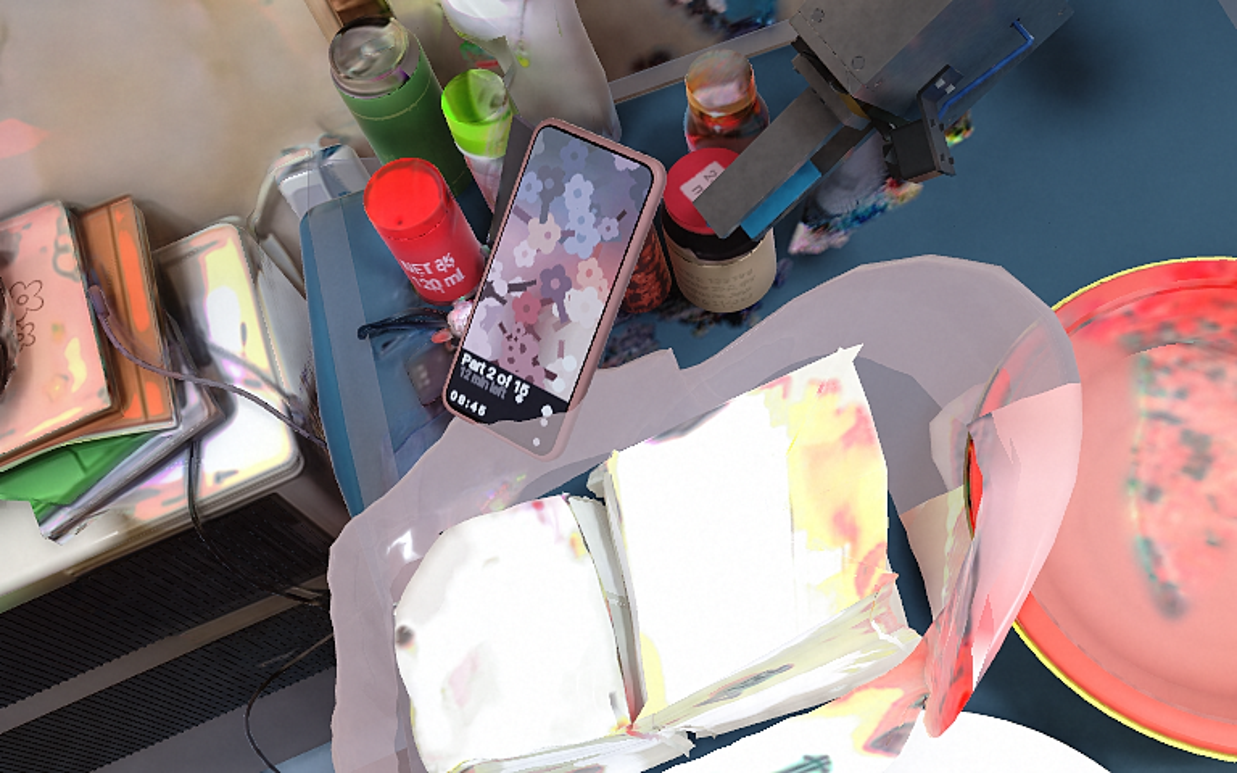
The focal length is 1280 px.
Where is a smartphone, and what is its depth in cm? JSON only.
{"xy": [538, 285], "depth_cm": 66.5}
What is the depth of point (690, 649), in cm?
53.9
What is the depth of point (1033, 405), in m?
0.512
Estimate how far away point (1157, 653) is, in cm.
57.4
